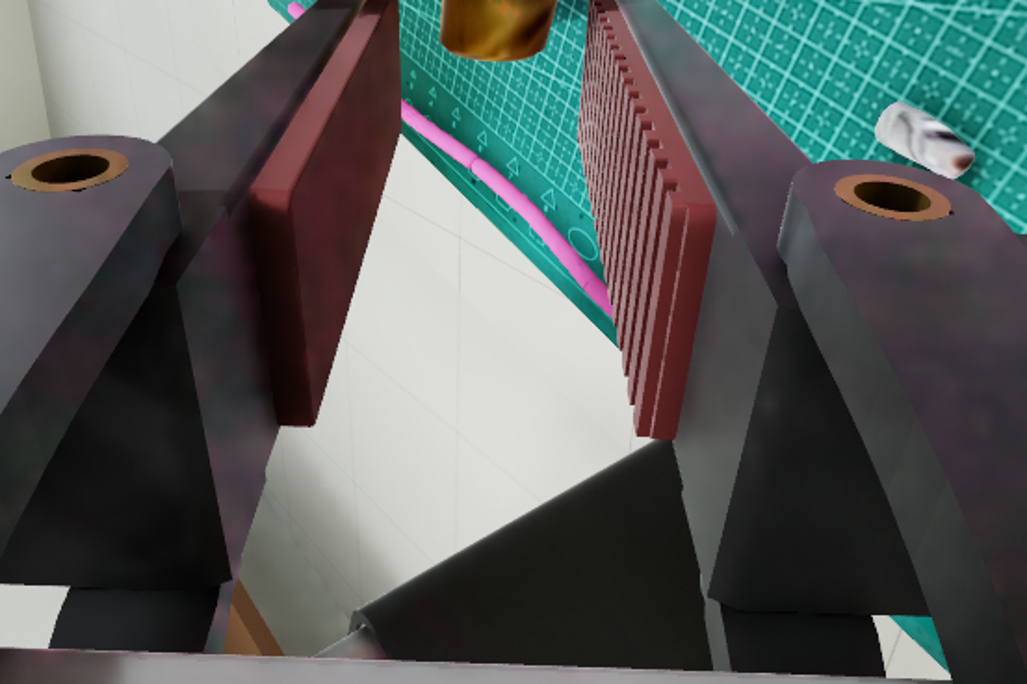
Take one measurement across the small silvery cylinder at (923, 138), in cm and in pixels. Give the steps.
Real size ~ 2.2 cm
Edge pixels: (880, 116), (971, 164)
Apparent size = sqrt((971 - 880)**2 + (164 - 116)**2) = 103 px
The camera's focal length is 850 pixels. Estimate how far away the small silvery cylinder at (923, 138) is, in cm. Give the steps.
Distance from the camera = focal length * real size / apparent size = 850 * 2.2 / 103 = 18.2 cm
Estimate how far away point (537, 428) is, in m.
1.665
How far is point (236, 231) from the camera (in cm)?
5.6
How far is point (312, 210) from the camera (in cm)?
6.6
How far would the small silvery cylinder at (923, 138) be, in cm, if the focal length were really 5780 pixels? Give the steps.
Distance from the camera = focal length * real size / apparent size = 5780 * 2.2 / 103 = 123.5 cm
